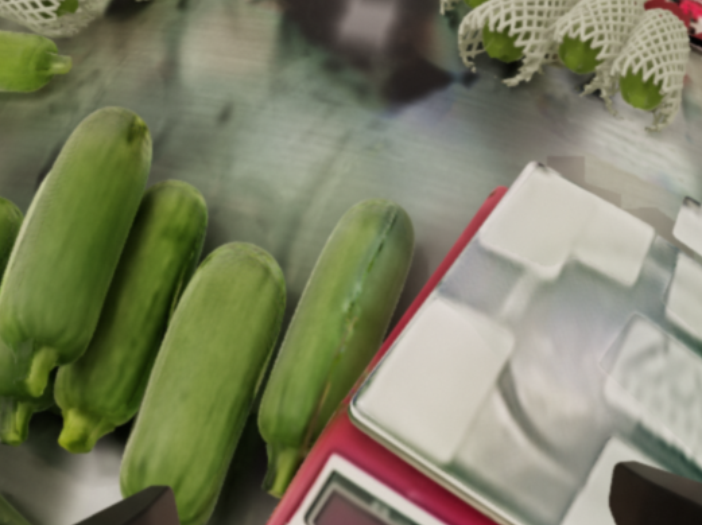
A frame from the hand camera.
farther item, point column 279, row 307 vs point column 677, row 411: point column 279, row 307
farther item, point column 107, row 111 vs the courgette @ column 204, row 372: point column 107, row 111
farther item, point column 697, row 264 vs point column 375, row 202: point column 375, row 202
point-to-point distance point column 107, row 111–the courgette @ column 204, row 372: 20.8 centimetres
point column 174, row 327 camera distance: 34.1 centimetres
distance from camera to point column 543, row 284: 30.7 centimetres
